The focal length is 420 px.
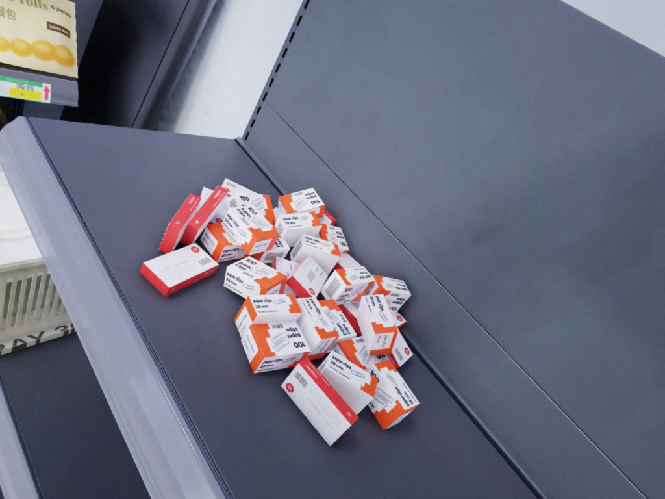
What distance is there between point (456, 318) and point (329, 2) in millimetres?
450

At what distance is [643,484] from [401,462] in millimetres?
230

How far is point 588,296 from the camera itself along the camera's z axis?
41.4cm

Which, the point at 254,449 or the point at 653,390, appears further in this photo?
the point at 653,390

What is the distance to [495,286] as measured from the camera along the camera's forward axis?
47.1 cm

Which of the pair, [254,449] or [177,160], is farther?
[177,160]

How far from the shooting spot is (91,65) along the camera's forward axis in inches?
40.84

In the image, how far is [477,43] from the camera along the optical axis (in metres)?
0.458

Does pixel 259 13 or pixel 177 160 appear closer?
pixel 177 160

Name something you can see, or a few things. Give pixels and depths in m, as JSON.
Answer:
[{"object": "paper clip box", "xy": [215, 239], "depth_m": 0.460}, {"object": "plastic basket", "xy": [30, 321], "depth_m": 0.712}]

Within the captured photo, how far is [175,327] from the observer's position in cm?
37.5

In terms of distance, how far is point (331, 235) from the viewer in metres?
0.570

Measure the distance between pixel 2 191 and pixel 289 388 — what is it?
653 mm

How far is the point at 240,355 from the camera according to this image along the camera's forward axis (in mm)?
389

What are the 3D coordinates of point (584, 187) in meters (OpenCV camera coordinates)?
(0.241, -0.059, 0.407)

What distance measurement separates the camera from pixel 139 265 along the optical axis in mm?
408

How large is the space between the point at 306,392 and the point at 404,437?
120 millimetres

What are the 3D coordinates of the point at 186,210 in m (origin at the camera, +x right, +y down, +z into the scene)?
(-0.153, -0.041, 0.445)
